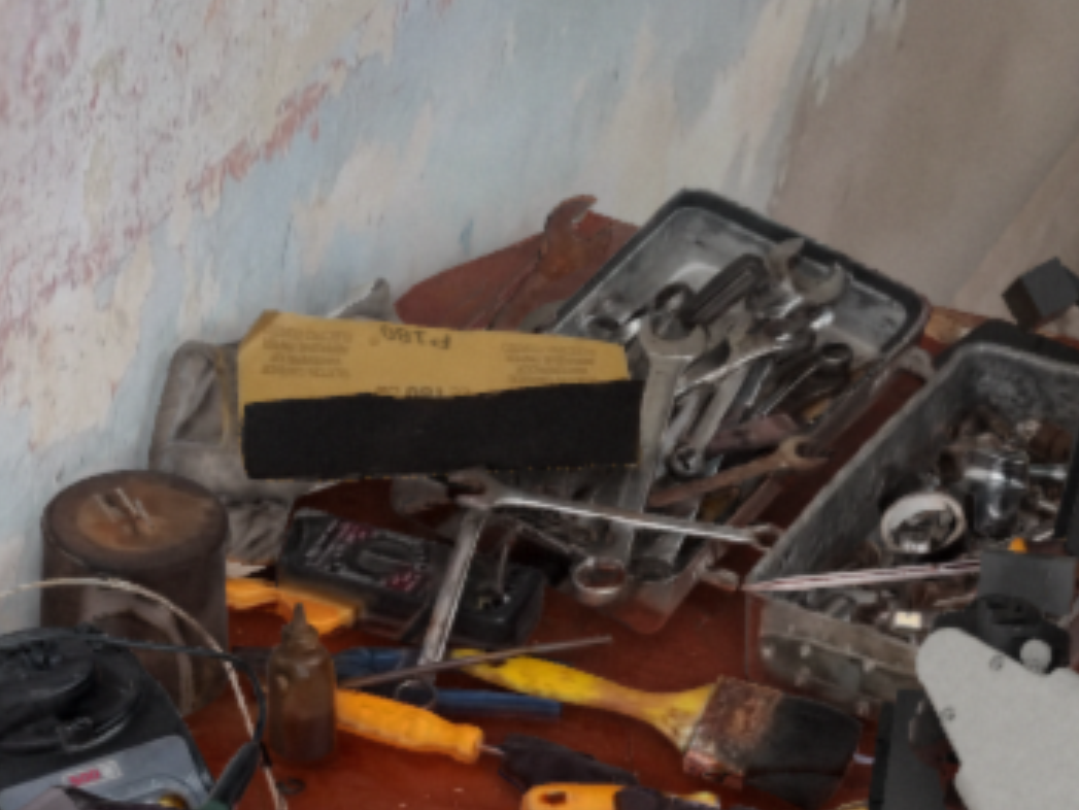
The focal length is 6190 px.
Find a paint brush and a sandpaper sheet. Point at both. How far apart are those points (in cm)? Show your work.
Paint brush: pixel (703, 721), depth: about 317.3 cm
Sandpaper sheet: pixel (289, 378), depth: about 330.6 cm
Gap across the image: about 28.0 cm
Depth gap = 330.6 - 317.3 = 13.3 cm
Total distance = sqrt(gap across the image^2 + depth gap^2) = sqrt(28.0^2 + 13.3^2) = 31.0 cm
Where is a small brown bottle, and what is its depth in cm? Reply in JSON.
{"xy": [289, 690], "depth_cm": 313.8}
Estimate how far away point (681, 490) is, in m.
3.30
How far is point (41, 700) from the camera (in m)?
3.01
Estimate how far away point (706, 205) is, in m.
3.49
